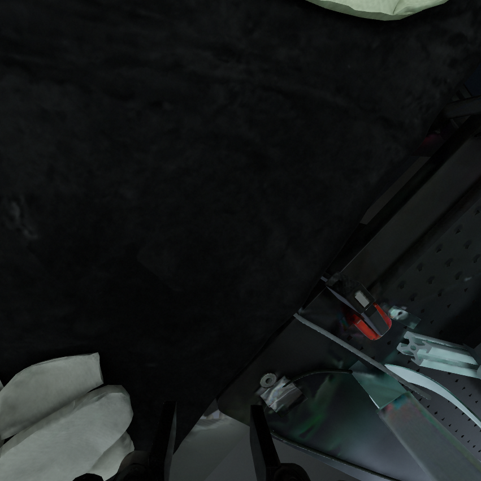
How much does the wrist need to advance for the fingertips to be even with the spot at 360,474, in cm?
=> 22.1 cm
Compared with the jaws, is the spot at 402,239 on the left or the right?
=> right
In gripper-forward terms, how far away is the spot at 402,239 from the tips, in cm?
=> 9.7 cm
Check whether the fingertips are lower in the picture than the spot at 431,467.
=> no
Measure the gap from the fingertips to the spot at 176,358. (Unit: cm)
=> 5.9 cm
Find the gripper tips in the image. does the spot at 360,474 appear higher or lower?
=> lower
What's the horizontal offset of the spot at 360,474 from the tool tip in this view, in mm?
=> right by 235 mm
